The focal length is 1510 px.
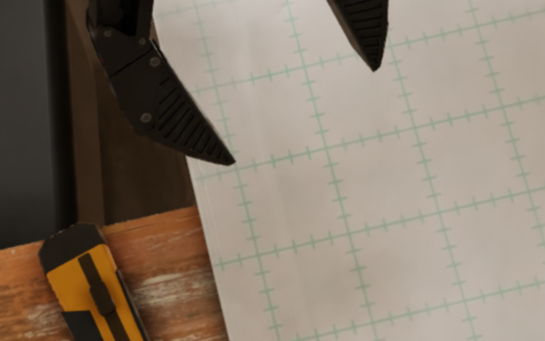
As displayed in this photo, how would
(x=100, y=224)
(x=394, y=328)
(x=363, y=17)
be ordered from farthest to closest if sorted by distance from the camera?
1. (x=100, y=224)
2. (x=394, y=328)
3. (x=363, y=17)

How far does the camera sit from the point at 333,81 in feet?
2.751

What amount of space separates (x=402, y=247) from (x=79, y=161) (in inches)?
21.12

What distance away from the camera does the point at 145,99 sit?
0.666m

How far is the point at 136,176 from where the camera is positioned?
1.584 meters

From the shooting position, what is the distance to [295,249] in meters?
0.810

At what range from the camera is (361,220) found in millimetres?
814

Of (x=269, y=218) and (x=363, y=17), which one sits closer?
(x=363, y=17)

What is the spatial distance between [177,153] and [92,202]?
0.780 ft

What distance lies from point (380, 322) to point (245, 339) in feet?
0.234

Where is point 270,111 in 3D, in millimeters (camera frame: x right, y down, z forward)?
(-1, -32, 834)

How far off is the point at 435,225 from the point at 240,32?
0.154m

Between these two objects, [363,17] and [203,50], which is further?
[203,50]

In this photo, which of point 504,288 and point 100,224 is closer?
point 504,288

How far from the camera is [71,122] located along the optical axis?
1.271m

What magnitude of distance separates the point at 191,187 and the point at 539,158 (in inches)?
31.21

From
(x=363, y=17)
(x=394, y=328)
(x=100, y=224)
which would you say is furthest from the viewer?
(x=100, y=224)

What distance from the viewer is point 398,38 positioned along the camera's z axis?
2.774 feet

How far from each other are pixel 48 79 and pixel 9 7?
7.5cm

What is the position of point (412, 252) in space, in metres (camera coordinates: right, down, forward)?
(0.074, 0.044, 0.808)

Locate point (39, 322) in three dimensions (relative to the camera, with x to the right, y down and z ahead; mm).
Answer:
(-124, 81, 806)

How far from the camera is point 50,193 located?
1.240m

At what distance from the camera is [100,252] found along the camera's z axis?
0.801m
